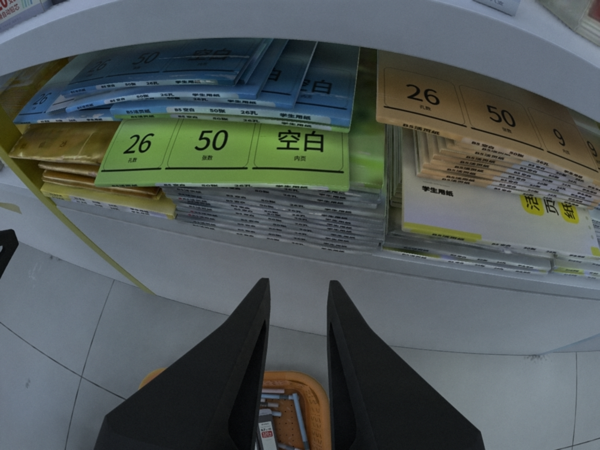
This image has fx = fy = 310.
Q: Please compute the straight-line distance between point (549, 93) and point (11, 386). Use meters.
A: 1.074
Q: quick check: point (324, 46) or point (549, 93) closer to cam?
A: point (549, 93)
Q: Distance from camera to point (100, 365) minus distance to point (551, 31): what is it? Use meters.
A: 0.458
